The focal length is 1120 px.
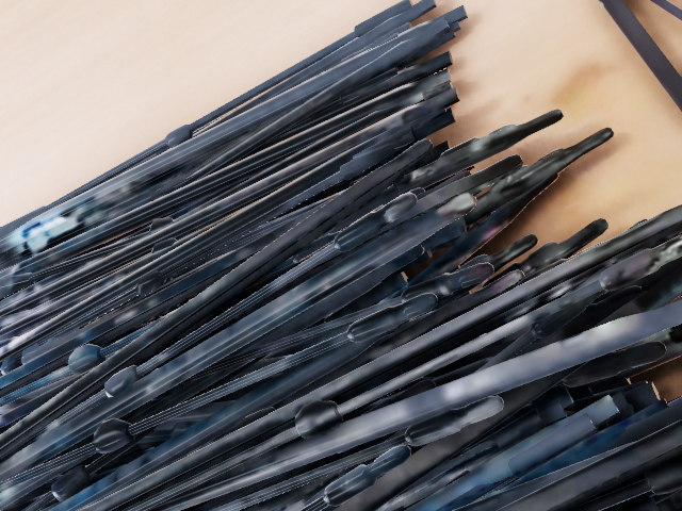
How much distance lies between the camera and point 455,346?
0.246 meters

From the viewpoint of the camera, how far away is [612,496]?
0.732 ft

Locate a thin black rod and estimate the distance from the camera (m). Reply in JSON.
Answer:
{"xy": [249, 473], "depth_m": 0.255}

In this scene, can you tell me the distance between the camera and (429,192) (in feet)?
0.913

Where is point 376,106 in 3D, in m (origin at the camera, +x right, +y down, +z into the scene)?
(0.010, -0.044, 0.329)

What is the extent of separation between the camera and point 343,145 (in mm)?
324

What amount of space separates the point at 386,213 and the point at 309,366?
4.1 centimetres

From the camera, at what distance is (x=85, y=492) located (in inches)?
11.13

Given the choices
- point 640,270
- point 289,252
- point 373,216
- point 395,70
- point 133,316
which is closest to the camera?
point 640,270

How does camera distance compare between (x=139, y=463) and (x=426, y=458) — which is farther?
(x=139, y=463)

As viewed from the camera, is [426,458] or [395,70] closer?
[426,458]

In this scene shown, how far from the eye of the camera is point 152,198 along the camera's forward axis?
370 mm

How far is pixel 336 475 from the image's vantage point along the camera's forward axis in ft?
0.828

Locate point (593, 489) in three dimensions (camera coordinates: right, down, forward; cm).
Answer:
(4.9, 4.5, 21.7)

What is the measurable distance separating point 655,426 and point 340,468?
0.068 m

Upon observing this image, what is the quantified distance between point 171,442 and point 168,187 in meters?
0.115

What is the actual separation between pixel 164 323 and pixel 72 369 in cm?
4.4

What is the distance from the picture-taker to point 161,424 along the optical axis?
0.952 feet
